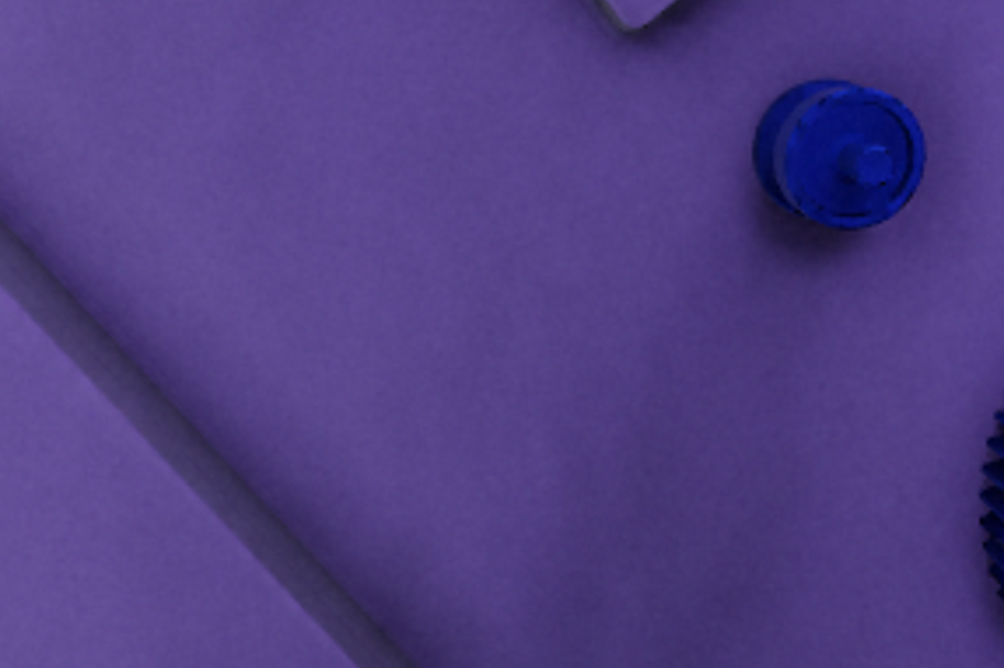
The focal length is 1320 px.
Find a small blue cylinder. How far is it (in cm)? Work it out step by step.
Position in the image: (827, 152)
Endpoints: (819, 223), (858, 84)
Apparent size = sqrt((858 - 819)^2 + (223 - 84)^2) = 144 px
Actual size: about 1.4 cm
Distance = focal length * actual size / apparent size = 1320 * 1.4 / 144 = 12.8 cm
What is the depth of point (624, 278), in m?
0.146
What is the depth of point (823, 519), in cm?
15.4
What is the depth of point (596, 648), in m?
0.158
